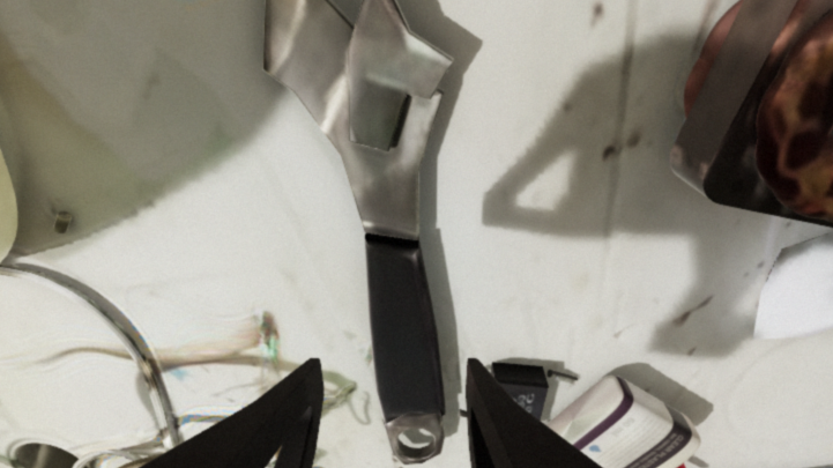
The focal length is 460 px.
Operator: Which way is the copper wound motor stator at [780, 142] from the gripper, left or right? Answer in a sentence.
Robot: To center on the copper wound motor stator, the arm must translate right.
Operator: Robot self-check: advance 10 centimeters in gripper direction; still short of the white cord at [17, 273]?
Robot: nope
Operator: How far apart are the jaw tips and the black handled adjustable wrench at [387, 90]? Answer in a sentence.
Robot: From the fingertips, the distance to the black handled adjustable wrench comes to 9 centimeters.
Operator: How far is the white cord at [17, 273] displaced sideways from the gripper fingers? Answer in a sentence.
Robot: The lateral move that lines the hand up with the white cord at [17, 273] is 18 centimeters to the left.
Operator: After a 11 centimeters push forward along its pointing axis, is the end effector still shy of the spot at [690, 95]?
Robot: nope
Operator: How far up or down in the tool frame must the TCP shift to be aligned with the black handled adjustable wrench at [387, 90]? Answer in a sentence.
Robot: The TCP, moving up or down in the tool frame to center on the black handled adjustable wrench at [387, 90], needs to go 7 centimeters up.
